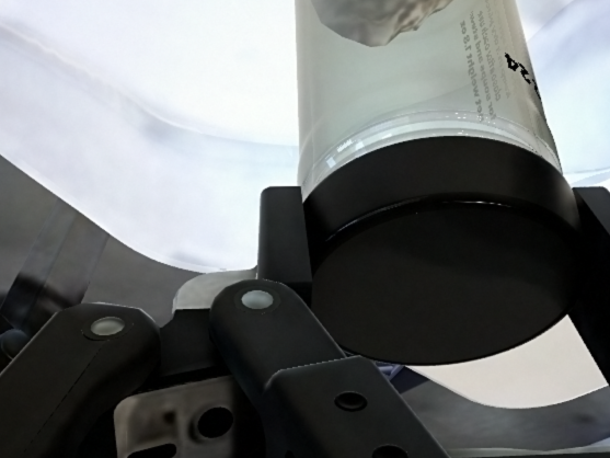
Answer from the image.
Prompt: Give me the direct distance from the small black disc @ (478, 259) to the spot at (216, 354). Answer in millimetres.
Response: 51

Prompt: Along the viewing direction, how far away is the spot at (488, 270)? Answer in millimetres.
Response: 154

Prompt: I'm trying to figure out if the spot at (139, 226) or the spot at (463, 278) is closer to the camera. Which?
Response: spot at (463, 278)

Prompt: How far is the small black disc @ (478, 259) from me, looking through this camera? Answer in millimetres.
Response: 152

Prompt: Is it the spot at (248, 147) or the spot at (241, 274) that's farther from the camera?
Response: spot at (248, 147)

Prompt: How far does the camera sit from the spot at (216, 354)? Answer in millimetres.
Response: 121

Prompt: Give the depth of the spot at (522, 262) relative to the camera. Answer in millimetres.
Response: 153

